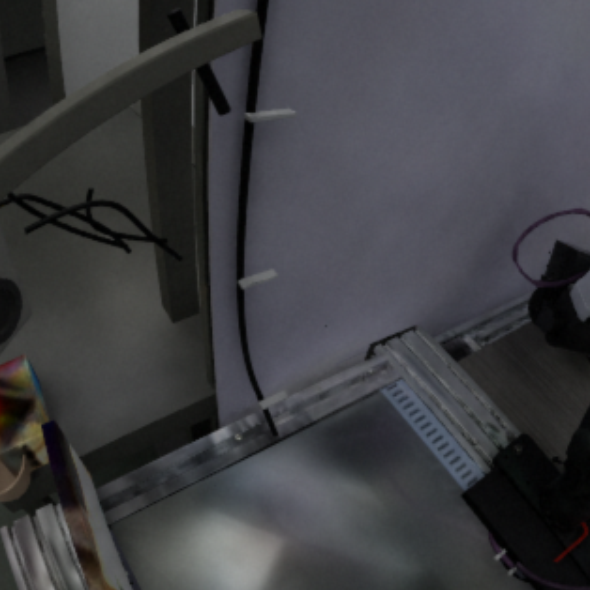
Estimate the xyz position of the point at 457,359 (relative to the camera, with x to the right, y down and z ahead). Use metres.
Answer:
(0.231, 0.086, 0.602)

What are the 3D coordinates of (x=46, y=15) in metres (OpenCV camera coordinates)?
(-0.704, -0.861, 1.006)

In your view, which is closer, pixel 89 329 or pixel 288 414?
pixel 288 414

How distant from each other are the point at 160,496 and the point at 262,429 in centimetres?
14.0

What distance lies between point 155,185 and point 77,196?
0.479 metres

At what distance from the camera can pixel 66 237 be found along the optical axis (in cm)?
71.7

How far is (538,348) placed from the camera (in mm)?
631

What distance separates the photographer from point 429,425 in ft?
1.651

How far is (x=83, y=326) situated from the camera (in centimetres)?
56.5

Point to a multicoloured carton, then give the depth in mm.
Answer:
(14, 389), 418 mm

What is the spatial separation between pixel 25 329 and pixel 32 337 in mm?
23

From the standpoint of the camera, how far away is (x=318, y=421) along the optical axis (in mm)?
494

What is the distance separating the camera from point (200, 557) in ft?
1.179

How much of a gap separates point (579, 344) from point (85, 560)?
0.550 metres

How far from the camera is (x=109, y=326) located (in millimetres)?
568

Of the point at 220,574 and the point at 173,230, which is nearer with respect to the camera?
the point at 220,574

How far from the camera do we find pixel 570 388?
578 millimetres

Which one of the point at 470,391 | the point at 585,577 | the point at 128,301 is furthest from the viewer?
the point at 128,301
